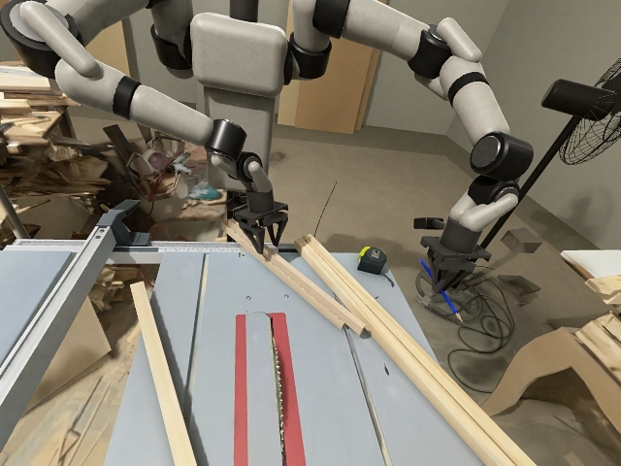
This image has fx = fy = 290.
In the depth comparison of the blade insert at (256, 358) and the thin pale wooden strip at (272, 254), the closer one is the blade insert.
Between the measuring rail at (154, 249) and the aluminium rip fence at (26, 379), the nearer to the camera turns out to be the aluminium rip fence.
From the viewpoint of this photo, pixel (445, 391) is 51.6 centimeters away.
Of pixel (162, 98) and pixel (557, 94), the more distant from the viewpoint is pixel (557, 94).
